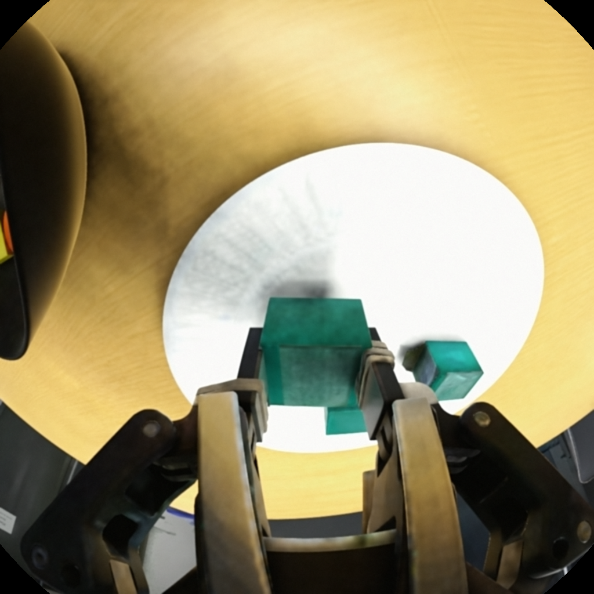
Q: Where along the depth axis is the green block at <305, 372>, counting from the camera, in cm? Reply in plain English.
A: It's roughly 9.2 cm from the lens.
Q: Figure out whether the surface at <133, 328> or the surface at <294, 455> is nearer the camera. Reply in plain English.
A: Looks like the surface at <133, 328>.
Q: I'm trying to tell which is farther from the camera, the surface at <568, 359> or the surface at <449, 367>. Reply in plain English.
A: Probably the surface at <568, 359>.
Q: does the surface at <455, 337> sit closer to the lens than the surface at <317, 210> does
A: No.
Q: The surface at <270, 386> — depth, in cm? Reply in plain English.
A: 9.8 cm, roughly.
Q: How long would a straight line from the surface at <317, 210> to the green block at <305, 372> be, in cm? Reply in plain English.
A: About 5.8 cm.
